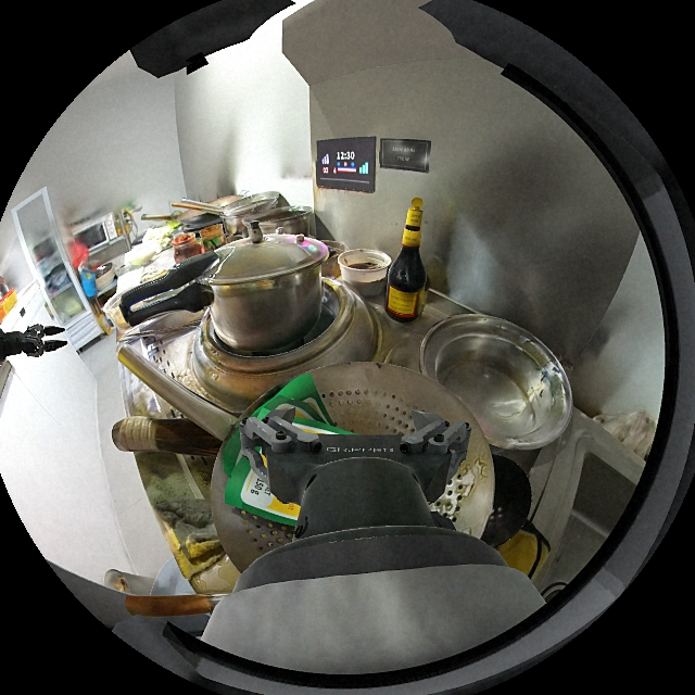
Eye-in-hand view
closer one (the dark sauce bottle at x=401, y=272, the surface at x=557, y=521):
the surface at x=557, y=521
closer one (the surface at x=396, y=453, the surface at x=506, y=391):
the surface at x=396, y=453
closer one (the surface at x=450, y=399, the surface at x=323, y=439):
the surface at x=323, y=439
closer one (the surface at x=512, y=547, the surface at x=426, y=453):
the surface at x=426, y=453
